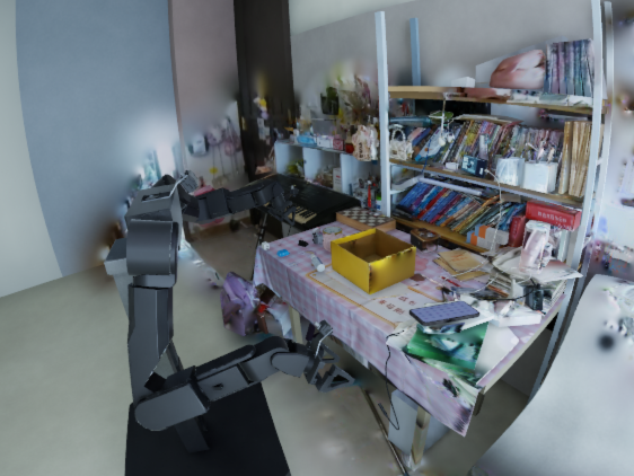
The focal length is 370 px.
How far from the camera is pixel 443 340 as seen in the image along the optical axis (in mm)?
894

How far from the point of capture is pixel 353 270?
48.69 inches

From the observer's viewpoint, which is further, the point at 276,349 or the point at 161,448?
the point at 161,448

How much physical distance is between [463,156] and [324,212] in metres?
0.77

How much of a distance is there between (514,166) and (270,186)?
2.976ft

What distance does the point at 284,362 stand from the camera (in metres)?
0.75

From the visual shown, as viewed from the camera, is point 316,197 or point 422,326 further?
point 316,197

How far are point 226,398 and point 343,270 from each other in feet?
2.42

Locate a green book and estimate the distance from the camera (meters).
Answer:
[463, 349], 0.850 meters

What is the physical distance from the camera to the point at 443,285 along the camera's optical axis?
1177 mm

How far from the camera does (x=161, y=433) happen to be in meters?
1.21

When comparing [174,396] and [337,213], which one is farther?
[337,213]

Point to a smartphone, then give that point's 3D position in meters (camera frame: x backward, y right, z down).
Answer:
[461, 310], at (-0.956, 0.405, 0.206)

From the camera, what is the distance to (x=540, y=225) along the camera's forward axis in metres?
0.98

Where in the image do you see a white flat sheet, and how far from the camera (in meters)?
(496,349), 0.860 meters

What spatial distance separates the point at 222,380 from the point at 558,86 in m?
1.30

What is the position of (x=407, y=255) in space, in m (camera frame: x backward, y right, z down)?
(-1.221, 0.310, 0.061)

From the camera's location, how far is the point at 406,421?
1.26 meters

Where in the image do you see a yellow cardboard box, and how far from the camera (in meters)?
(375, 263), 1.153 meters

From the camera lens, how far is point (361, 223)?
65.79 inches

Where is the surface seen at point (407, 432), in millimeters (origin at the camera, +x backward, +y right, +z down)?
(-1276, 352, 774)
